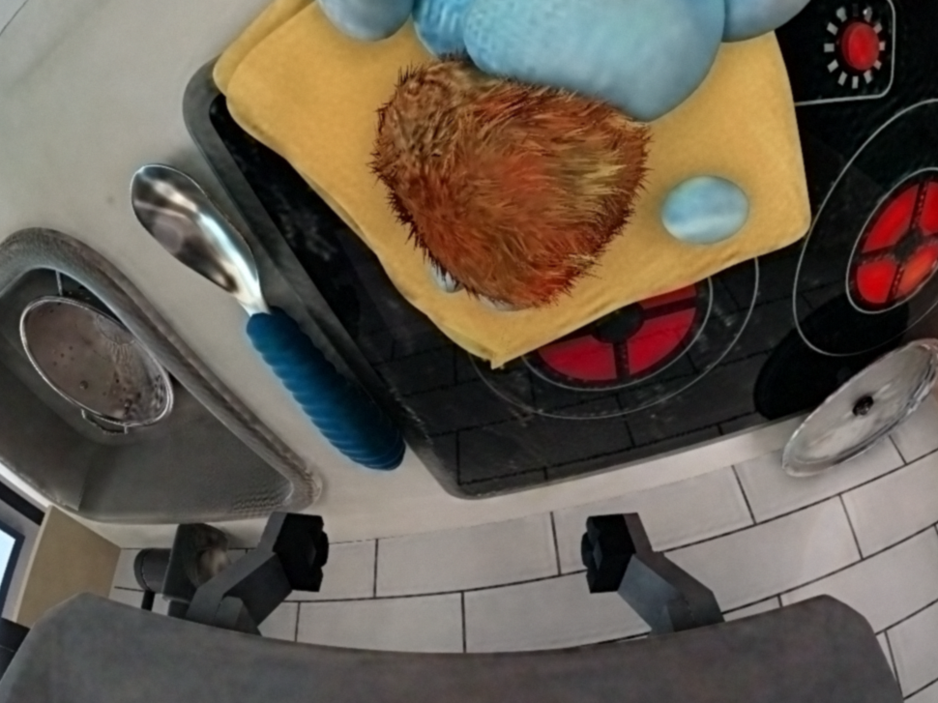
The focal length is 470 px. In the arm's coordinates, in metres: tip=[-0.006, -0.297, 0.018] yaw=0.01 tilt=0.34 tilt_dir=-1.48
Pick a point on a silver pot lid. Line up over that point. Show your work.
Silver pot lid: at (850, 431)
Going straight down, the gripper lands at: (451, 416)
Offset right in the image ≈ 0.191 m
Offset up in the image ≈ -0.019 m
Image right, in the arm's axes = (cos(yaw), sin(yaw)) = (cos(0.01), sin(0.01)) = (1.000, 0.010)
Image up, in the arm's axes = (-sin(yaw), cos(yaw)) = (-0.010, 1.000)
Move = offset right × image right + offset up × image up = 0.191 × (1.000, 0.010) + (-0.019) × (-0.010, 1.000) = (0.191, -0.017) m
New position = tip + move = (-0.006, -0.297) + (0.191, -0.017) = (0.185, -0.314) m
Length of the move = √(0.191² + (-0.017)²) = 0.192 m
Lined up before moving (within 0.02 m)? 0.192 ≥ 0.02, so no
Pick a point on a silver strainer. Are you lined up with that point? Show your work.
Silver strainer: at (104, 350)
Going straight down, the gripper lands at: (451, 416)
Offset right in the image ≈ -0.204 m
Offset up in the image ≈ -0.031 m (measured parallel to the ground, though from here the point appears above the landing spot)
Image right, in the arm's axes = (cos(yaw), sin(yaw)) = (cos(0.01), sin(0.01)) = (1.000, 0.010)
Image up, in the arm's axes = (-sin(yaw), cos(yaw)) = (-0.010, 1.000)
Move = offset right × image right + offset up × image up = -0.204 × (1.000, 0.010) + (-0.031) × (-0.010, 1.000) = (-0.204, -0.033) m
New position = tip + move = (-0.006, -0.297) + (-0.204, -0.033) = (-0.210, -0.330) m
Length of the move = √((-0.204)² + (-0.033)²) = 0.207 m
Lined up (within 0.02 m)? 0.207 ≥ 0.02, so no
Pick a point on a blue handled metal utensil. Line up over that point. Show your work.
Blue handled metal utensil: at (344, 408)
Going straight down, the gripper lands at: (451, 416)
Offset right in the image ≈ -0.031 m
Offset up in the image ≈ 0.021 m
Image right, in the arm's axes = (cos(yaw), sin(yaw)) = (cos(0.01), sin(0.01)) = (1.000, 0.010)
Image up, in the arm's axes = (-sin(yaw), cos(yaw)) = (-0.010, 1.000)
Move = offset right × image right + offset up × image up = -0.031 × (1.000, 0.010) + 0.021 × (-0.010, 1.000) = (-0.031, 0.021) m
New position = tip + move = (-0.006, -0.297) + (-0.031, 0.021) = (-0.037, -0.276) m
Length of the move = √((-0.031)² + 0.021²) = 0.037 m
Lined up before moving (within 0.02 m)? 0.037 ≥ 0.02, so no
